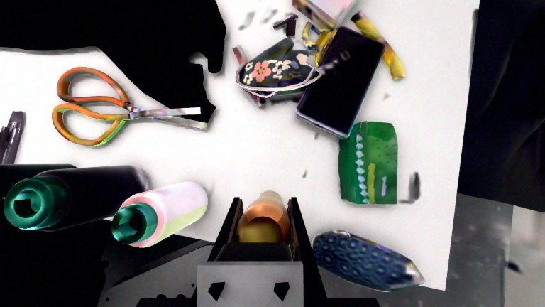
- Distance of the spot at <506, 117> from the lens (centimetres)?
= 67.0
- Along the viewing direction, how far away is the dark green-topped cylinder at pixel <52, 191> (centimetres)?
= 15.7
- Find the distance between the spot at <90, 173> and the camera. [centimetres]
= 19.2
